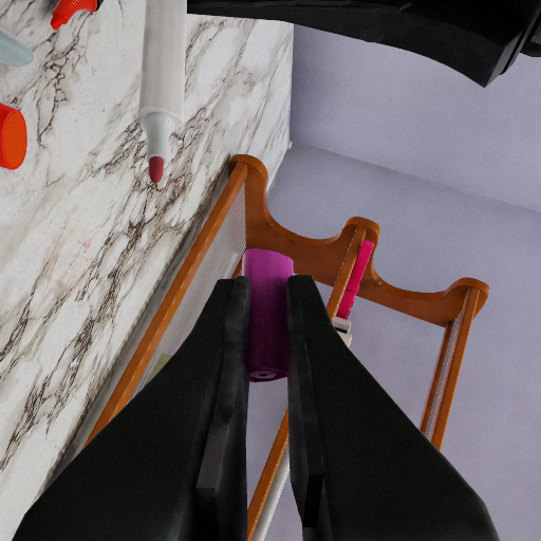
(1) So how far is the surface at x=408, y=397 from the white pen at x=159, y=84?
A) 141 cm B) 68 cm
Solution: B) 68 cm
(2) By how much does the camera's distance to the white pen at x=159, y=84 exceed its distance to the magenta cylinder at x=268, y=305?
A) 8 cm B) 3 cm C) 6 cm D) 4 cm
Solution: B) 3 cm
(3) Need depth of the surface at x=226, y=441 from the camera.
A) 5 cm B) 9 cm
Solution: B) 9 cm
